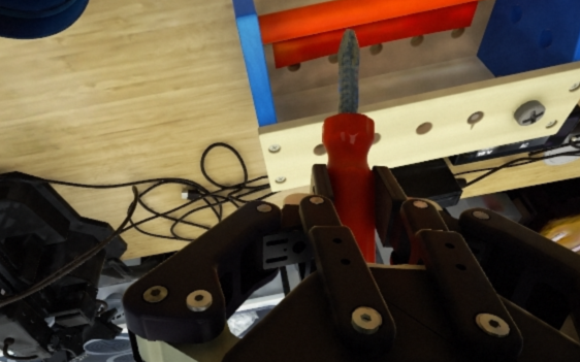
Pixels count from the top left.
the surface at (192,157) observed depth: 0.427 m.
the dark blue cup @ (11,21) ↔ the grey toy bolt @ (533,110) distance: 0.335 m.
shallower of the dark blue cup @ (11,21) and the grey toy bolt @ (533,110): The dark blue cup.
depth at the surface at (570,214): 1.037 m.
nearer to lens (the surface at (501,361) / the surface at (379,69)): The surface at (501,361).
